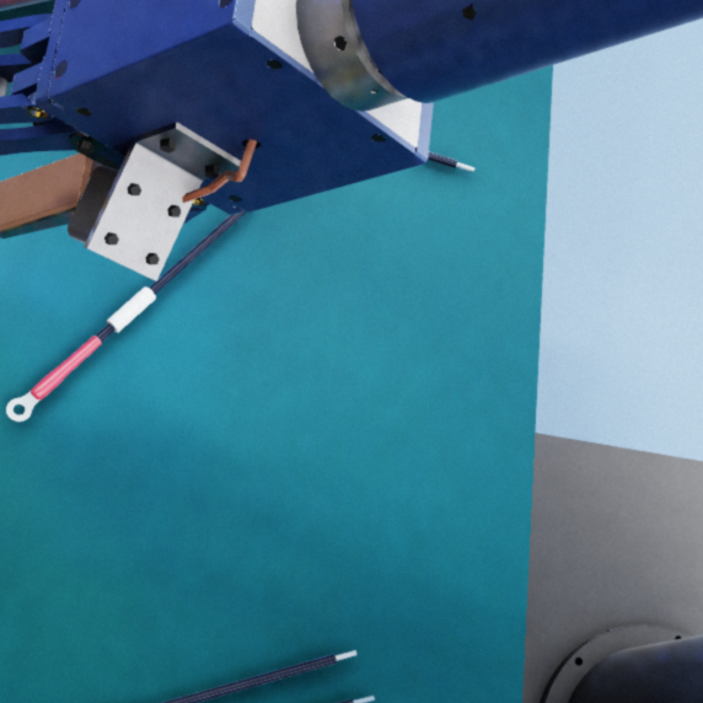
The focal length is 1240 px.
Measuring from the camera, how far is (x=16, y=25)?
377 mm

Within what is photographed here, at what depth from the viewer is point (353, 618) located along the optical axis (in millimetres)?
561

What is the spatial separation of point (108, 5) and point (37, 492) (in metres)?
0.262

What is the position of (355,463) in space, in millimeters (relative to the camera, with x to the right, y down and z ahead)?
(2, 53, 584)

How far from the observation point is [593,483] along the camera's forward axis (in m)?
1.014

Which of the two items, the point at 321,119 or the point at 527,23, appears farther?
the point at 321,119

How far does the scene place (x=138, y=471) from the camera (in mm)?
557

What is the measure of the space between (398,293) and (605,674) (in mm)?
432

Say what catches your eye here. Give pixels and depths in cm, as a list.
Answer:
- finished wire (66,368): 55.6 cm

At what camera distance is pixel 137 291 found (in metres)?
0.583

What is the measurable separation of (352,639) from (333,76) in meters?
0.310

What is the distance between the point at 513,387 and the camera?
0.618 meters

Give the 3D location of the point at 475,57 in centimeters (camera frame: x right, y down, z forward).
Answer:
(3.0, -7.1, 29.9)

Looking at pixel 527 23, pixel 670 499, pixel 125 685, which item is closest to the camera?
pixel 527 23

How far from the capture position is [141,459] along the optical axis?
55.9 cm

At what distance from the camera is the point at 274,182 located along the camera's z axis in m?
0.384

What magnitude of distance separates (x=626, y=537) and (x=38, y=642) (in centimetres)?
60.1

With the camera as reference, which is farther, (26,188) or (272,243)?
(272,243)
